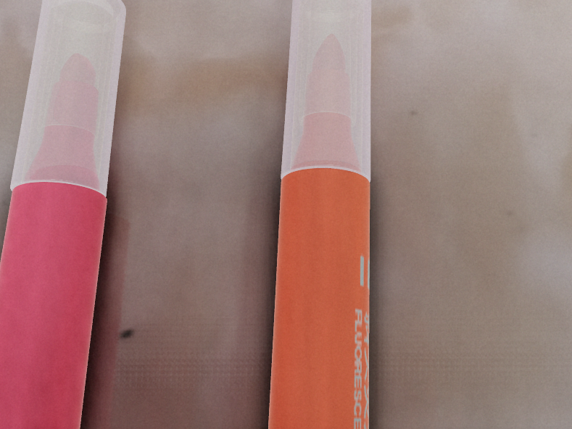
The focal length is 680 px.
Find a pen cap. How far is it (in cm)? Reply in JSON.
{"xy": [79, 67], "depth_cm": 11.4}
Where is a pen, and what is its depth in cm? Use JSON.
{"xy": [24, 349], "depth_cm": 9.7}
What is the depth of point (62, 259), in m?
0.103
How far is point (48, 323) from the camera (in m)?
0.099
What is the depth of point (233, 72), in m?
0.130
